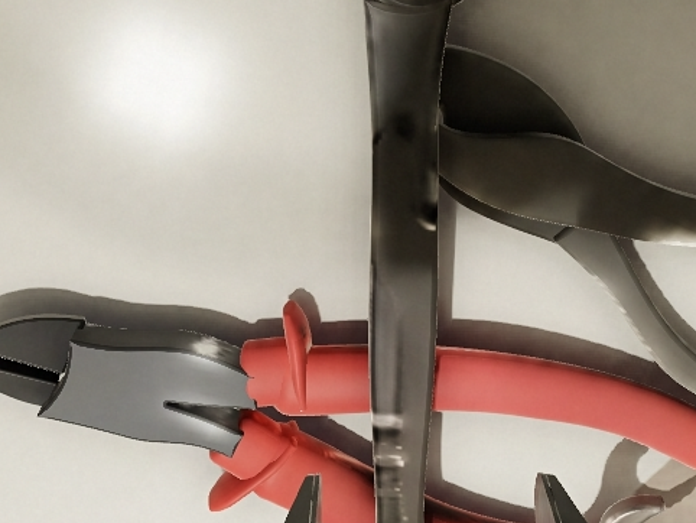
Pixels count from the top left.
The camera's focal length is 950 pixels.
### Tell me the distance from the viewpoint to the slip joint pliers located at (496, 126).
(1) 169 mm (2) 101 mm
1

### How far is the red handled side cutters located at (113, 383) from where the picture was taken?
(1) 113 mm (2) 42 mm (3) 69 mm (4) 185 mm
4

### Estimate the camera's range to the spot at pixel (419, 239).
(1) 46 mm (2) 87 mm (3) 166 mm
3

### Measure the slip joint pliers located at (496, 126) to the red handled side cutters located at (113, 383), straight line.
(1) 132 mm (2) 88 mm
2

### Find the depth of the spot at pixel (618, 270).
(1) 93 mm (2) 179 mm (3) 49 mm
2

### Estimate the camera's range to the spot at pixel (123, 348).
(1) 338 mm (2) 626 mm (3) 183 mm (4) 1158 mm
3

### Say the depth of the spot at pixel (140, 334).
(1) 89 mm (2) 42 mm (3) 20 mm (4) 188 mm
4

